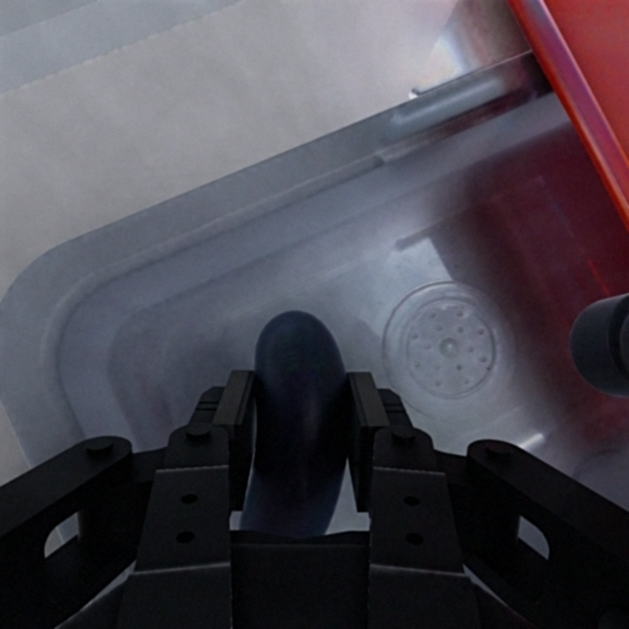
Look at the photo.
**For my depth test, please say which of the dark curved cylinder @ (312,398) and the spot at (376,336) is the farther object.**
In this photo, of the dark curved cylinder @ (312,398) and the spot at (376,336), the more distant one is the spot at (376,336).

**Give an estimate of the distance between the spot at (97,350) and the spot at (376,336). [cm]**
A straight line from the spot at (97,350) to the spot at (376,336) would be 11 centimetres long.

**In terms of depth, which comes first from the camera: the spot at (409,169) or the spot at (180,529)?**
Of the spot at (180,529) and the spot at (409,169), the one nearer the lens is the spot at (180,529).

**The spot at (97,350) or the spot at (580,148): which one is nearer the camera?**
From the camera's viewpoint, the closer of the spot at (97,350) and the spot at (580,148) is the spot at (97,350).

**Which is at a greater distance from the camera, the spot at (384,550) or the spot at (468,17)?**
Depth comparison of the spot at (384,550) and the spot at (468,17): the farther is the spot at (468,17).

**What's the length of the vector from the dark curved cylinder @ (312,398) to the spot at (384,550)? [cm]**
Measured in 3D, the distance from the dark curved cylinder @ (312,398) to the spot at (384,550) is 7 centimetres.

